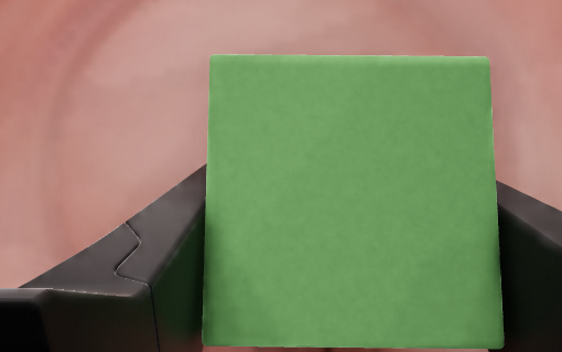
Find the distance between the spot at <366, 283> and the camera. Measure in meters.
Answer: 0.084 m
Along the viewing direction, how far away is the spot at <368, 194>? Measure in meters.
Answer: 0.086 m
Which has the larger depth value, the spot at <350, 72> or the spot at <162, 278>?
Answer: the spot at <350, 72>
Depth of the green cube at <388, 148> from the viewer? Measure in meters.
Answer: 0.086 m
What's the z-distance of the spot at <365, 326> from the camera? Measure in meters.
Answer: 0.084 m
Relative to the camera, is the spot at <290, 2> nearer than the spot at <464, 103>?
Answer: no
